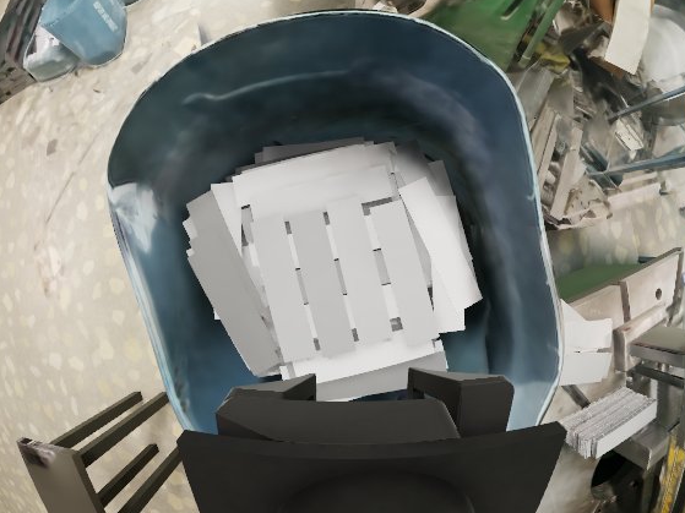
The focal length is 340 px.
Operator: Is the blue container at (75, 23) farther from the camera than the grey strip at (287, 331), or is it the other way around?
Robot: The blue container, it's more distant.
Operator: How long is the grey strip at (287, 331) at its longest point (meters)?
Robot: Somewhere around 0.150 meters.
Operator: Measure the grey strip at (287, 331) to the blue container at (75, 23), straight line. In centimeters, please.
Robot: approx 164.2 centimeters
